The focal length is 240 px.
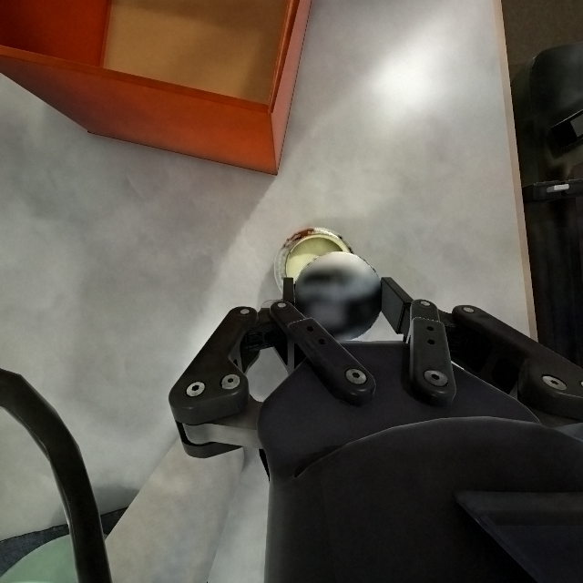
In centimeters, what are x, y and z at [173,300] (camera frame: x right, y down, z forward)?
(-13.0, 1.0, 25.9)

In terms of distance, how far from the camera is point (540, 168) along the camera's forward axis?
0.913 feet

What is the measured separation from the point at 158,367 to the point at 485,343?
29.3 centimetres

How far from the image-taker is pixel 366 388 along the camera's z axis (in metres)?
0.068

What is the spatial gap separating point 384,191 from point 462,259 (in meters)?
0.114

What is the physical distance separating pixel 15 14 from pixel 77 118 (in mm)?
62

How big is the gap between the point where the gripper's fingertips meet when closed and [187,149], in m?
0.202

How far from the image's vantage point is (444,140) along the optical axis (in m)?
0.251

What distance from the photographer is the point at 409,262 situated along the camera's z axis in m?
0.261

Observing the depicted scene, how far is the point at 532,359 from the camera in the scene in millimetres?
85

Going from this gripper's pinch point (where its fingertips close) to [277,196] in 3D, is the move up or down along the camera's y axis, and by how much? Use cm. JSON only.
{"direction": "up", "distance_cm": 9.9}

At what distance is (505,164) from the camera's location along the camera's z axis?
25.4cm

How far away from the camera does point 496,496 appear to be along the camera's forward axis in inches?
1.09

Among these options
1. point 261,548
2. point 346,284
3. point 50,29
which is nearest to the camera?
point 346,284

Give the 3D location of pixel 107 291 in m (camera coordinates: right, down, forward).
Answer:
(-0.201, -0.001, 0.257)

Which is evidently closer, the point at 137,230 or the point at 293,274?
the point at 293,274

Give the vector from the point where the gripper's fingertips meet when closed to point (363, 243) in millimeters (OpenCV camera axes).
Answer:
(48, -49, 87)

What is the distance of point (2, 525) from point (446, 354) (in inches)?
19.99

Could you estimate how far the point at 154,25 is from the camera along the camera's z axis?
0.766 ft

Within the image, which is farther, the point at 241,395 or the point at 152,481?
the point at 152,481

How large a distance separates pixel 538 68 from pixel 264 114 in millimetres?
351

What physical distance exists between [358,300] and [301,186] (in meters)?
0.154

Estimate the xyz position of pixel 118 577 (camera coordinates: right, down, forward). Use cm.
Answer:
(-9.7, 16.0, 13.2)

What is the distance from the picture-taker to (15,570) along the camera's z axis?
0.215 m

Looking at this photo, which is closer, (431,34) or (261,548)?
(431,34)

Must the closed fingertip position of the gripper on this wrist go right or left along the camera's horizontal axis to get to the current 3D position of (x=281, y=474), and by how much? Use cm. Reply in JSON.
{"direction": "left", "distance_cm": 3.4}

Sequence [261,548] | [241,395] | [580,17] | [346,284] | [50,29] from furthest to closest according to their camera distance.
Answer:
[580,17] > [261,548] > [50,29] > [346,284] > [241,395]
